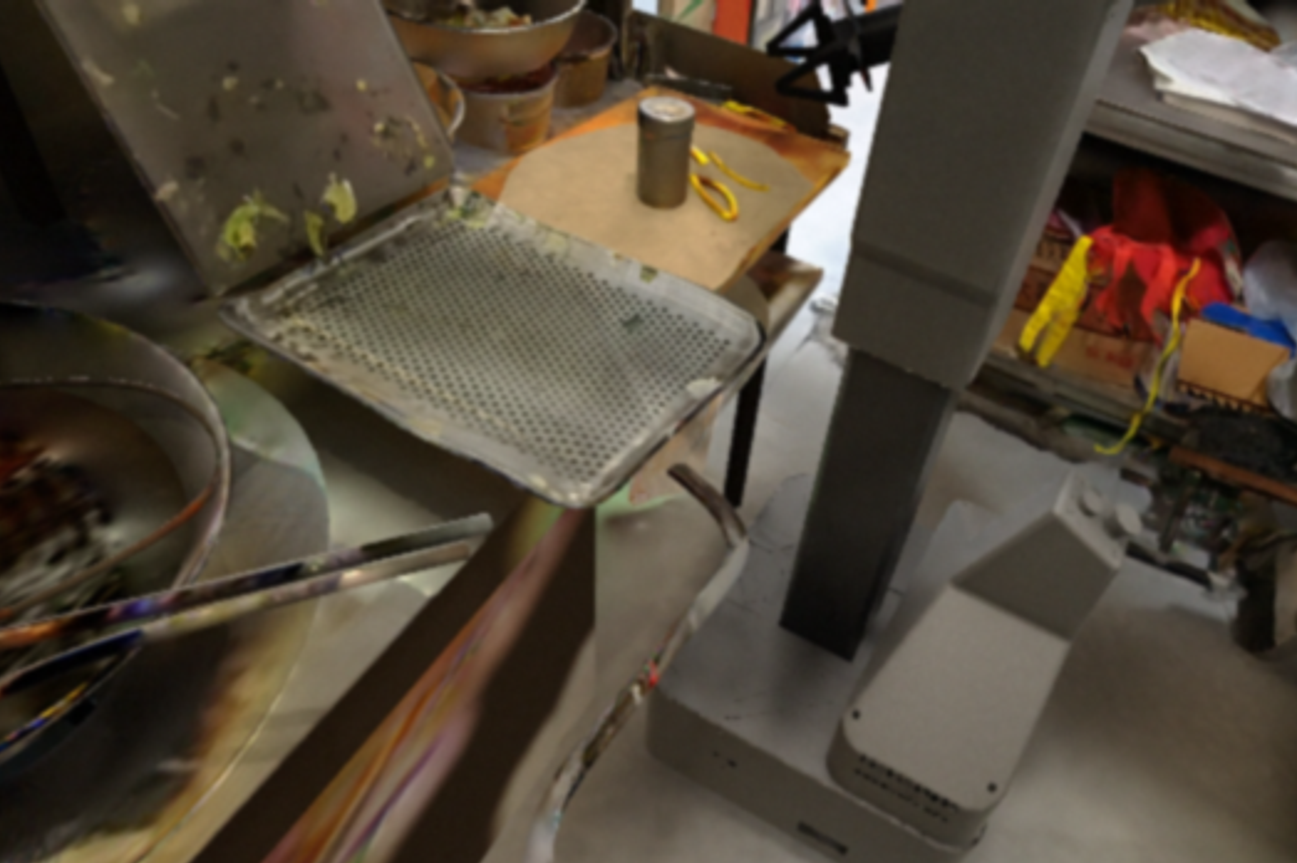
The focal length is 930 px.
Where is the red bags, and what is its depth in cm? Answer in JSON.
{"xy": [1151, 216], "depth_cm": 181.3}
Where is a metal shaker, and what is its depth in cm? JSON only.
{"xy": [655, 122], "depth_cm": 104.4}
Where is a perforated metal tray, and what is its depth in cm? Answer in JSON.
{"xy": [512, 278], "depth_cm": 91.6}
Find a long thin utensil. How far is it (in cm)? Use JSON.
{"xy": [437, 556], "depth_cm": 53.7}
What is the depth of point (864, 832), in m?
1.244
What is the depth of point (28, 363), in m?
0.699
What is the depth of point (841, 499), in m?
1.164
